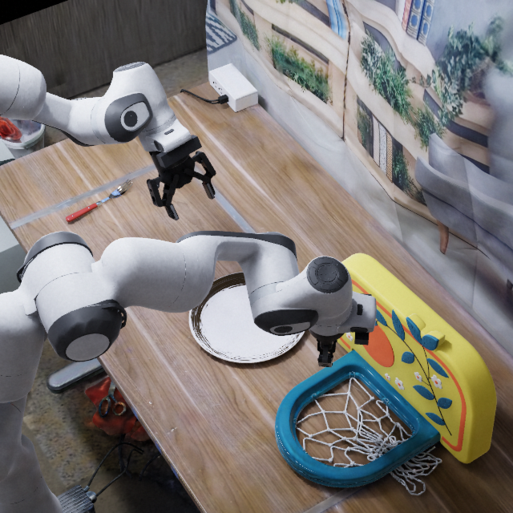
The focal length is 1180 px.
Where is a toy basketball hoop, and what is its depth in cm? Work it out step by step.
Location: (453, 395)
Edge pixels: (358, 486), (434, 311)
Apparent size = sqrt((434 - 358)**2 + (486 - 311)**2) = 191 px
Physical size ~ 36.9 cm
Distance from the camera = focal length * physical size / apparent size = 1180 * 36.9 / 191 = 228.0 cm
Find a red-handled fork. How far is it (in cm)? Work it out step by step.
Location: (68, 218)
Edge pixels: (67, 221), (131, 183)
Apparent size = sqrt((131 - 67)**2 + (221 - 183)**2) = 74 px
Physical size ~ 18.9 cm
Distance from the camera = focal length * physical size / apparent size = 1180 * 18.9 / 74 = 301.4 cm
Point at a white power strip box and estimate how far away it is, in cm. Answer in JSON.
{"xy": [236, 86], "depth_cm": 308.1}
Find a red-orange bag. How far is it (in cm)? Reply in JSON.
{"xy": [95, 392], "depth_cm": 351.1}
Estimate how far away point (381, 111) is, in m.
2.528
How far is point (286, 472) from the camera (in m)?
2.324
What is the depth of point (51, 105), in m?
2.339
